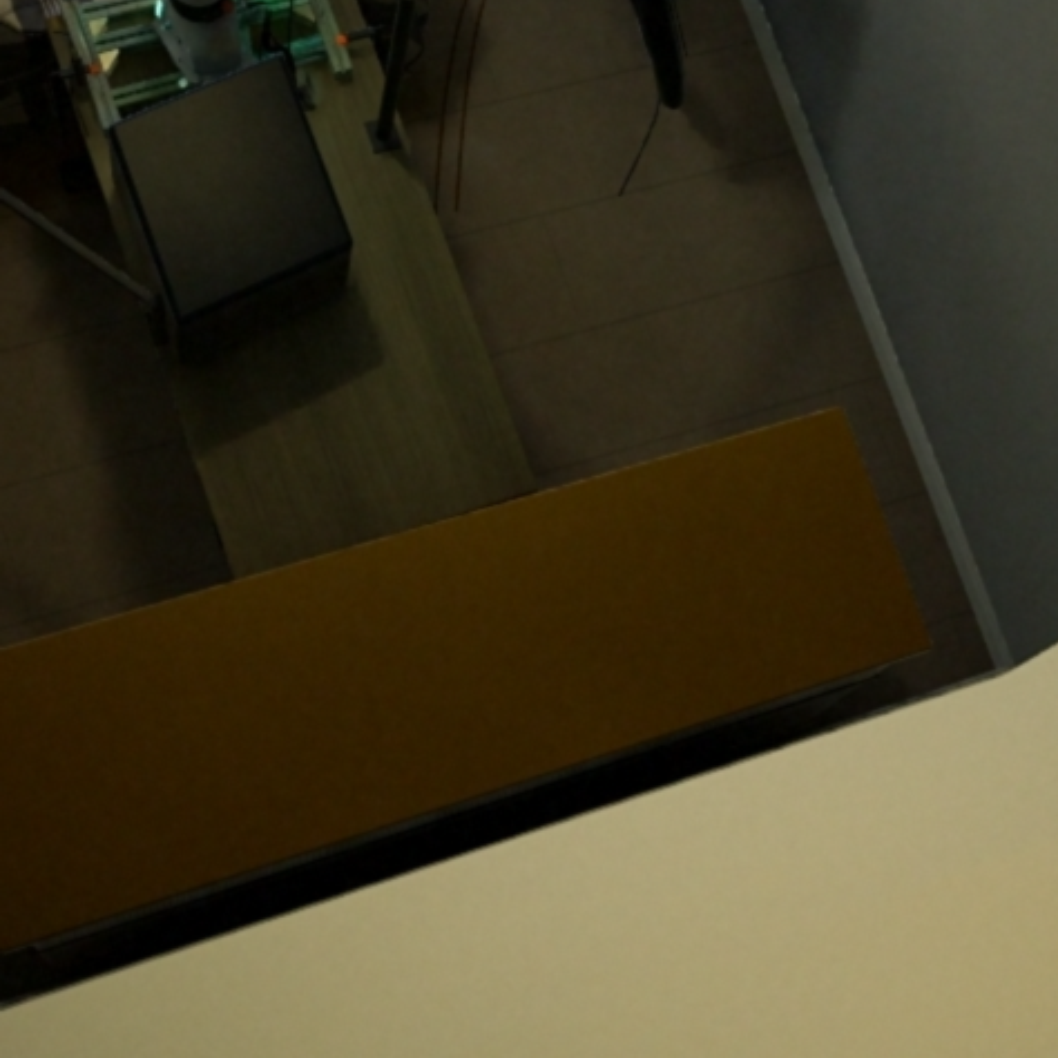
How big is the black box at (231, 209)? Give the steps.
Physical size ≈ 46.1 cm
Opposite edges: (186, 91), (274, 323)
Size in pixels = √((274 − 186)² + (323 − 91)²) = 248 px
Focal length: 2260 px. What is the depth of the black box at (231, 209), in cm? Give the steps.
Distance = focal length × physical size / size in pixels = 2260 × 46.1 / 248 = 420.1 cm
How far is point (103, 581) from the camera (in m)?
4.946
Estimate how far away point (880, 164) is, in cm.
517.5
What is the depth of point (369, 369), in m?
4.420
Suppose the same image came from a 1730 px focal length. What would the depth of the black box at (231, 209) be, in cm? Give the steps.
Distance = focal length × physical size / size in pixels = 1730 × 46.1 / 248 = 321.6 cm
